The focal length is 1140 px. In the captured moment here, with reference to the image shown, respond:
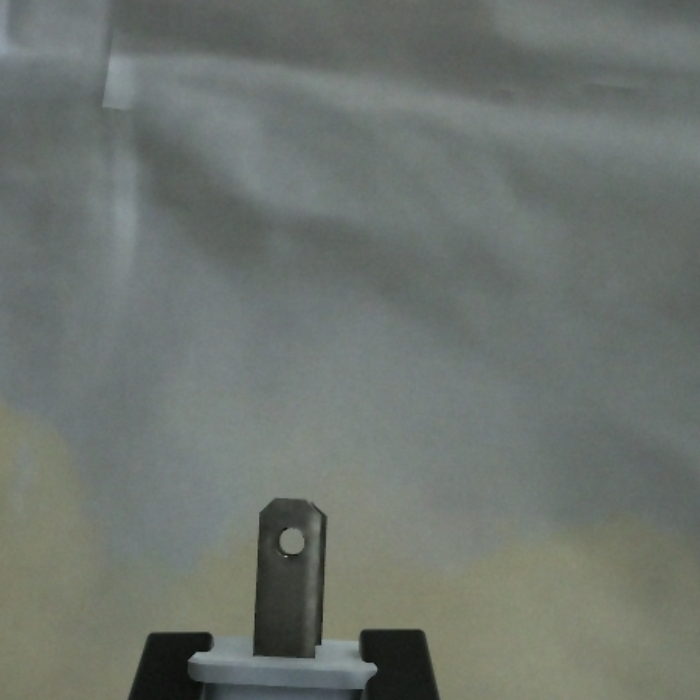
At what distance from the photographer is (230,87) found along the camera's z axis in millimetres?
266

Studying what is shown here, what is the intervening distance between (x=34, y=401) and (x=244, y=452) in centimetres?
5.3

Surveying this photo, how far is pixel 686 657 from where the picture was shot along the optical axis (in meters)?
0.258

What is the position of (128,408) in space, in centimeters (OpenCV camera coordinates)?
(-5.3, 1.4, 26.8)

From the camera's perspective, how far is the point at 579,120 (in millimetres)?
273

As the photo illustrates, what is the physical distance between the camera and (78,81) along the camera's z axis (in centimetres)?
26.3

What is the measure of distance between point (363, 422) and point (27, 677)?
0.320ft

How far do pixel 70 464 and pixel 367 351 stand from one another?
0.076m

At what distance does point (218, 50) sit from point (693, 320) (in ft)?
0.414

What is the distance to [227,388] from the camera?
0.267m

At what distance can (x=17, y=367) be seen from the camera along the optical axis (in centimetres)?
27.3

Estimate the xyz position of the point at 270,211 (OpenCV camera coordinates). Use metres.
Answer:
(-0.019, -0.033, 0.269)

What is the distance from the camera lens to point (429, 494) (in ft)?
0.868

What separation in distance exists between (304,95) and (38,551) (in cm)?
12.4

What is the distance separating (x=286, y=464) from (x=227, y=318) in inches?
1.46

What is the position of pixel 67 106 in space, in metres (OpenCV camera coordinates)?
(-0.065, -0.056, 0.261)

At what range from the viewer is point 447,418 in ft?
0.874

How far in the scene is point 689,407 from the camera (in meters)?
0.264
